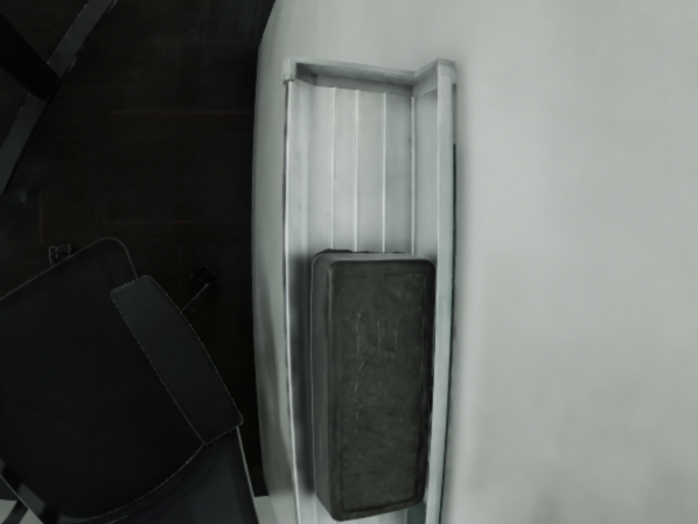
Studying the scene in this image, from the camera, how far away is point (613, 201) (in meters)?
0.110

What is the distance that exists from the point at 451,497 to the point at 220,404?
22.44 inches

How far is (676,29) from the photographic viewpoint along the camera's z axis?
0.268ft

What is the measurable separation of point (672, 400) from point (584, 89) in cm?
9.3

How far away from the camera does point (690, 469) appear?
8.1 centimetres

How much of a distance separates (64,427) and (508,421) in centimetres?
86.7

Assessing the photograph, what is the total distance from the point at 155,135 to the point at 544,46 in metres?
1.244

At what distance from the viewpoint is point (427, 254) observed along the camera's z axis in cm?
20.8

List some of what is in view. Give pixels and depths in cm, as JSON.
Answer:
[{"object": "eraser", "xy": [371, 288], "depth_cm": 18.5}, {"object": "office chair", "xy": [124, 382], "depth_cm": 75.1}]

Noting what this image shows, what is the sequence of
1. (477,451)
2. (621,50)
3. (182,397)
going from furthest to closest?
(182,397), (477,451), (621,50)

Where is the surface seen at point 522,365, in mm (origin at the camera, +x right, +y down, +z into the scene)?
(62, 38, 150)

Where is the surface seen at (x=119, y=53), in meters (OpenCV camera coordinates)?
(-0.683, -0.608, 1.110)

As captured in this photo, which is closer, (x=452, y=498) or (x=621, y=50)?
(x=621, y=50)

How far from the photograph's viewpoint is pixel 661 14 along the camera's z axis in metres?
0.085

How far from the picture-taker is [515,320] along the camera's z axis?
0.155 meters

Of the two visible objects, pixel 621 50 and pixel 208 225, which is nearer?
pixel 621 50

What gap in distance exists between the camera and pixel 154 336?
2.001 feet

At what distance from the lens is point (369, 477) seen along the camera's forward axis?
0.191 meters
